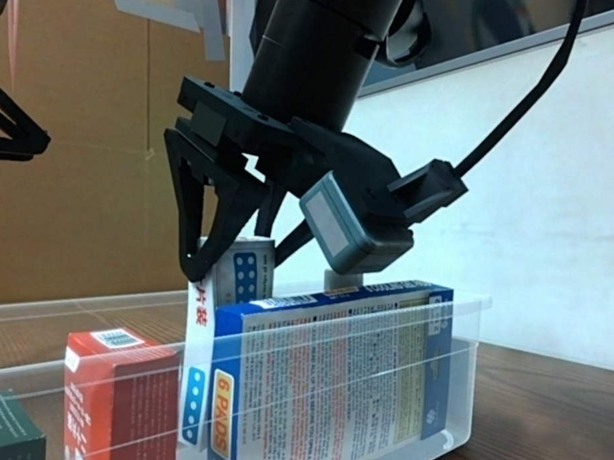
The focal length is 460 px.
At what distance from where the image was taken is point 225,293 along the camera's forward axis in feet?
0.852

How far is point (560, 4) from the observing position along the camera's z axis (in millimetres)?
561

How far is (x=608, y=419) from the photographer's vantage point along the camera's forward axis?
13.82 inches

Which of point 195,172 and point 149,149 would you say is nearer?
point 195,172

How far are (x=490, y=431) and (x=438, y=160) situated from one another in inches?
8.83

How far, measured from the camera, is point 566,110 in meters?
0.521

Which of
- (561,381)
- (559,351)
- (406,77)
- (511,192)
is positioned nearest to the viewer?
(561,381)

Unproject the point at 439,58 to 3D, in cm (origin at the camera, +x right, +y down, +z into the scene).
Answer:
(20.0, -25.9, 69.8)

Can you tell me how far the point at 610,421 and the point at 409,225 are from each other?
0.262 meters

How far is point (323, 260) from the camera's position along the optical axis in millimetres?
847

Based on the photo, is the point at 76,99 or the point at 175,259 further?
the point at 175,259

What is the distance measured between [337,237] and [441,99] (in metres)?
0.528

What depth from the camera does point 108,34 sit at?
37.13 inches

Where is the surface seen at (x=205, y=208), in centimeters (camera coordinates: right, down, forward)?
(-23.4, -4.9, 107.6)

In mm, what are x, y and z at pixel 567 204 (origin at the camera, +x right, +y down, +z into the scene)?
(297, -30, 519)

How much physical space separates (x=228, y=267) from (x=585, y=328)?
436mm

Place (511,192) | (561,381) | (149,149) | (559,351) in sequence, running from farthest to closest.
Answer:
(149,149) > (511,192) > (559,351) > (561,381)

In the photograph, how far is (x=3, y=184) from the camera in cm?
83.4

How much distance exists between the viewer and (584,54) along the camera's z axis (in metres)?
0.508

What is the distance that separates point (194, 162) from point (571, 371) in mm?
450

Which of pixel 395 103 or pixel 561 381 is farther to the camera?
pixel 395 103

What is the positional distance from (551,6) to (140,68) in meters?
0.774

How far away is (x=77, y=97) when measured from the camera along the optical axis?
0.908 metres
